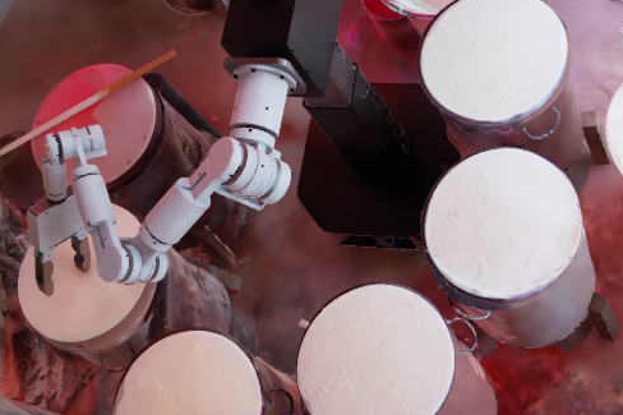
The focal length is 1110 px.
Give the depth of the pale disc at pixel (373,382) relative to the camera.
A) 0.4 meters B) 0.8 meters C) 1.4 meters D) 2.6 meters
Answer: D)
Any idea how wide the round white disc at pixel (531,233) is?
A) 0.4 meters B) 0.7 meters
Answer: A)
